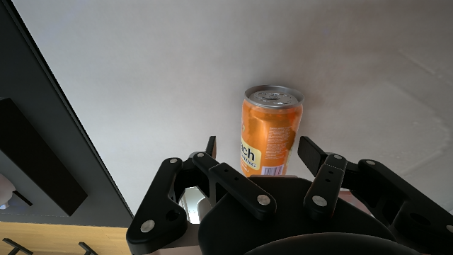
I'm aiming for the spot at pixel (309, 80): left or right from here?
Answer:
right
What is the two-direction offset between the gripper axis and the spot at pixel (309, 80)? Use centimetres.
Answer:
right 5.5 cm, then up 6.1 cm
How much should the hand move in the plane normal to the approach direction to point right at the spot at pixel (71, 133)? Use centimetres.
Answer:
left 31.2 cm, then down 3.7 cm
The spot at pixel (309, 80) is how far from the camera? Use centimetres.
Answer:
approximately 16.2 cm
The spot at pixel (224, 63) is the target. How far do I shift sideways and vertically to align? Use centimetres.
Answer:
left 3.5 cm, then up 7.7 cm
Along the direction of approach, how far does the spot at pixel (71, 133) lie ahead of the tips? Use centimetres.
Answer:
approximately 9.2 cm
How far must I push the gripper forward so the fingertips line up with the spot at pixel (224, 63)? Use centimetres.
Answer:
approximately 1.4 cm
